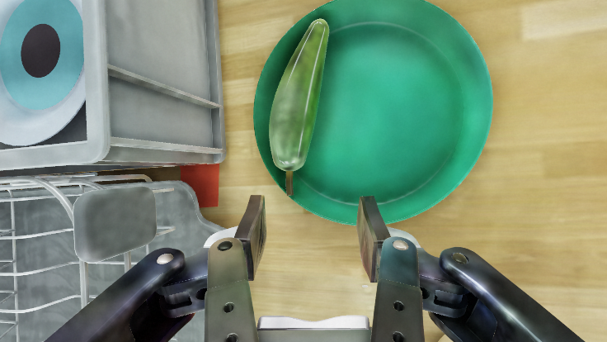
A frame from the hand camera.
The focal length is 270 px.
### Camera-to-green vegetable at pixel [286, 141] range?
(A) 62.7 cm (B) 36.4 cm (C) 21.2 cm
C

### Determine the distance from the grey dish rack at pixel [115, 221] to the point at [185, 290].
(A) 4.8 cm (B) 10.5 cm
B

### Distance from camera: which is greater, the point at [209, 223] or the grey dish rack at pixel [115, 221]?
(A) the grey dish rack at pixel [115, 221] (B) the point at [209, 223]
B

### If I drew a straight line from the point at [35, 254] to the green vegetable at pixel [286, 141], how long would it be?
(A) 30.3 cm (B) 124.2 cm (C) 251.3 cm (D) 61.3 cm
A

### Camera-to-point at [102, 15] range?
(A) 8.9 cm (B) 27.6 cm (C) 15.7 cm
C

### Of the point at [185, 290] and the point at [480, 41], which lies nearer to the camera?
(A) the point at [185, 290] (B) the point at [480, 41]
A

